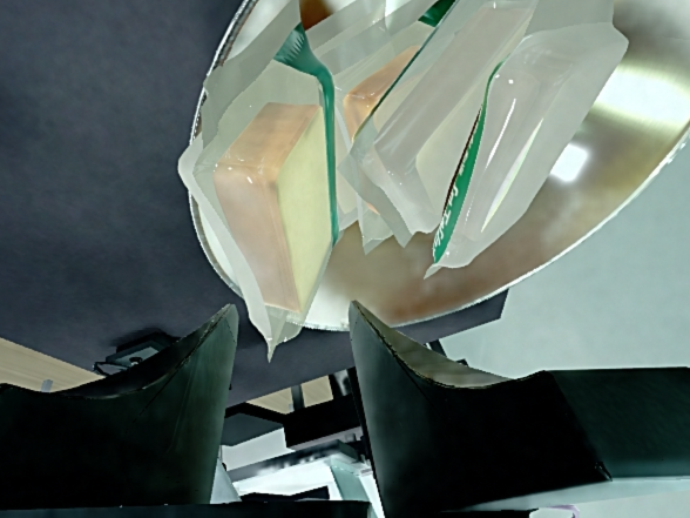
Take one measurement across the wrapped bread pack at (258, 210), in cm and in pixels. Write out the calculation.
Real size ~ 15.0 cm
Edges: (253, 40), (263, 335)
Size in the image = sqrt((263 - 253)**2 + (335 - 40)**2) = 295 px
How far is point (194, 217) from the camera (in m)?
0.166
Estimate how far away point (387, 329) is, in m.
0.108
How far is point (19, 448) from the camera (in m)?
0.038
